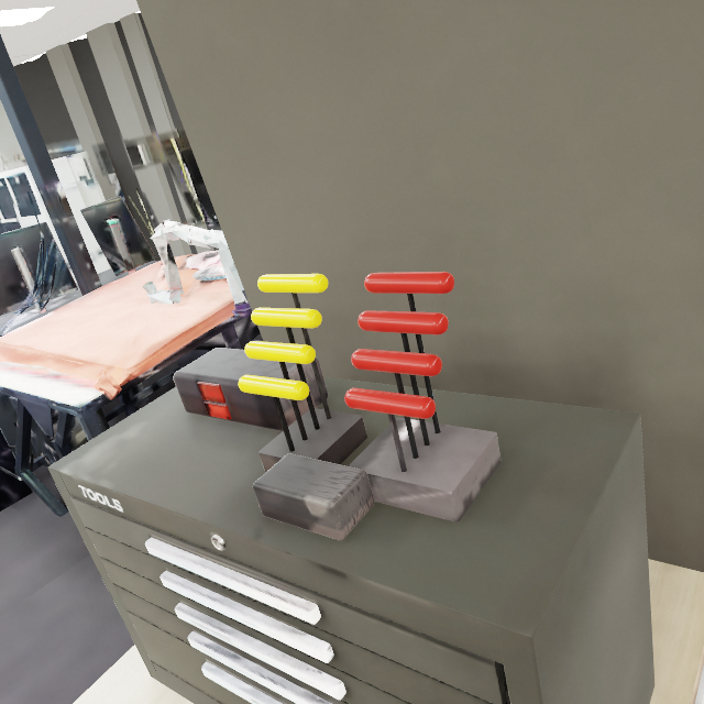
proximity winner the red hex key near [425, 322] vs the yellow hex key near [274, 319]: The red hex key.
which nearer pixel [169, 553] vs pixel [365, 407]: Pixel [365, 407].
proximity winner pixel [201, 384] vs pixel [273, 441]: Pixel [273, 441].
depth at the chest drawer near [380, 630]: 551 mm.
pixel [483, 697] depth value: 506 mm.
